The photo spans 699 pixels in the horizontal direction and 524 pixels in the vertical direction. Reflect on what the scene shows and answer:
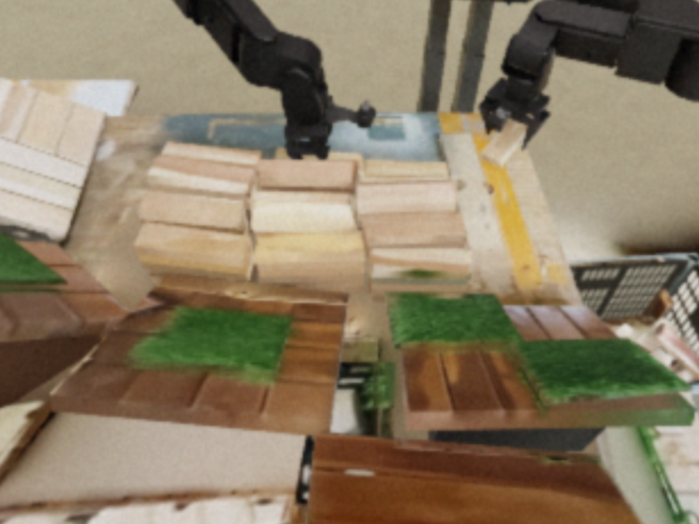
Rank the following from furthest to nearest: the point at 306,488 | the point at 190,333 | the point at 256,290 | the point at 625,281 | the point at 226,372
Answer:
the point at 625,281 > the point at 256,290 > the point at 190,333 > the point at 226,372 > the point at 306,488

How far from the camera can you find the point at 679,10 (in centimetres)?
77.8

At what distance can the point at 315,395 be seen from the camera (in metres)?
0.548

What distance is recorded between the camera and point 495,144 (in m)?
1.009

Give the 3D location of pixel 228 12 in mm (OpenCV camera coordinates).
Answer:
(-158, -342, 785)

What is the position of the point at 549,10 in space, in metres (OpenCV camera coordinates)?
(0.333, -0.407, 0.853)

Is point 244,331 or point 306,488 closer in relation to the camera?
point 306,488

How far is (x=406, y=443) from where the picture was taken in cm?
49.4

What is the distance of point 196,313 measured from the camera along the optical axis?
2.318 ft

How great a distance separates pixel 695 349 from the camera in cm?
116.5

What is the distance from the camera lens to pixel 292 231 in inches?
30.99

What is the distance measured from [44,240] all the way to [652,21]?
37.89 inches

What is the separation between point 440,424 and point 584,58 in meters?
0.706

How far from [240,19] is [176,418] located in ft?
1.765

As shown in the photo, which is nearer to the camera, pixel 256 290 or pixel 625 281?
pixel 256 290

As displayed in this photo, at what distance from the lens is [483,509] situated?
0.389 meters

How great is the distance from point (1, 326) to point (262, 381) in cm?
28.0
